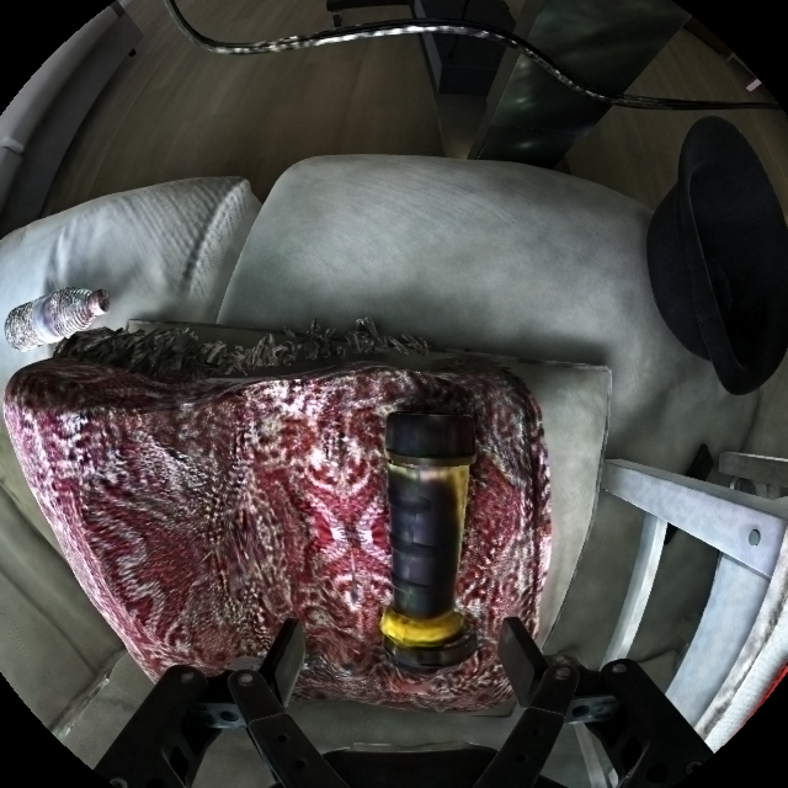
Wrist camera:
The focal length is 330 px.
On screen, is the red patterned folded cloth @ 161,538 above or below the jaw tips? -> Above
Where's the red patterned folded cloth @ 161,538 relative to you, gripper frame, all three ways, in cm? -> 15.3 centimeters to the left, 1.2 centimeters up and 4.0 centimeters forward
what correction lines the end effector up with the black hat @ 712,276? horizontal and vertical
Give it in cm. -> 30.1 centimeters to the right and 22.0 centimeters up
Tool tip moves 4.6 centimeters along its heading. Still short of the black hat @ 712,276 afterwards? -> Yes
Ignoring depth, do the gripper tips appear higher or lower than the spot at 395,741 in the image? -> Higher
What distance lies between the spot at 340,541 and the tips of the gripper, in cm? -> Approx. 10.4 centimeters
